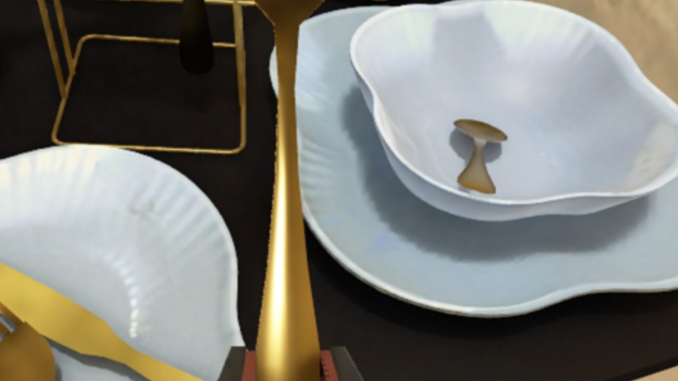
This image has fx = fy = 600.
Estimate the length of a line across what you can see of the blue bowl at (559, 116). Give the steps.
Real span ~ 16.7 cm
Edges: (373, 118), (668, 98)
Span in the image = sqrt((668 - 373)**2 + (118 - 98)**2) = 296 px
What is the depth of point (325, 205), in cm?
32.3
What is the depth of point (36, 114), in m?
0.380
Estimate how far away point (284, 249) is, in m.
0.180
